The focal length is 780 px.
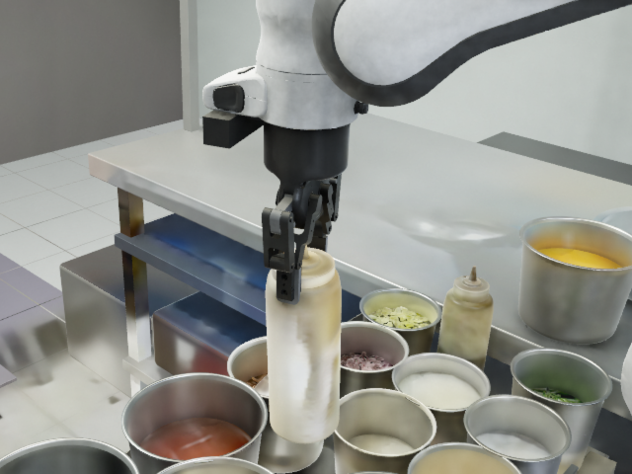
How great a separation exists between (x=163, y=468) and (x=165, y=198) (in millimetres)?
809

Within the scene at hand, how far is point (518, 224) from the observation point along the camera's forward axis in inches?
56.72

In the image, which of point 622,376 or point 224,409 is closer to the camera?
point 622,376

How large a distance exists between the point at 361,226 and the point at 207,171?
0.394 meters

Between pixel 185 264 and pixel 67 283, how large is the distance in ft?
2.643

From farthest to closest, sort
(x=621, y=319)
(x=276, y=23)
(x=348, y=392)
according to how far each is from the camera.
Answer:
(x=621, y=319) → (x=348, y=392) → (x=276, y=23)

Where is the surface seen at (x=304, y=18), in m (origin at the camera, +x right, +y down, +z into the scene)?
(-0.009, -0.167, 0.594)

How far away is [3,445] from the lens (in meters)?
2.077

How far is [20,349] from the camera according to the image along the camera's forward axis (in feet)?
8.159

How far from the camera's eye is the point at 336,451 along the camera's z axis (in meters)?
0.901

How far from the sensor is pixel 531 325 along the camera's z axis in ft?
3.611

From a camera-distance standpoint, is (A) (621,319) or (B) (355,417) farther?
(A) (621,319)

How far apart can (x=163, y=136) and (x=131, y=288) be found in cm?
36.4

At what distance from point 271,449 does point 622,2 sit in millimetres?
680

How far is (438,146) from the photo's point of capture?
6.003 feet

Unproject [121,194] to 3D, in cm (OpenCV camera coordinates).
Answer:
(-43.3, -9.6, 173.5)

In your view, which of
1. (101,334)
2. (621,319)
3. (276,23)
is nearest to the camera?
(276,23)

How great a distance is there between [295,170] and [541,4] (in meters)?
0.253

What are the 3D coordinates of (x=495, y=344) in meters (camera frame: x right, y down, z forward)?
(0.256, 0.153, 1.118)

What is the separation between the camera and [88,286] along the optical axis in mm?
2237

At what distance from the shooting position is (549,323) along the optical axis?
1.074m

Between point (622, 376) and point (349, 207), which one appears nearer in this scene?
point (622, 376)

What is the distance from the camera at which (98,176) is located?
1684 millimetres
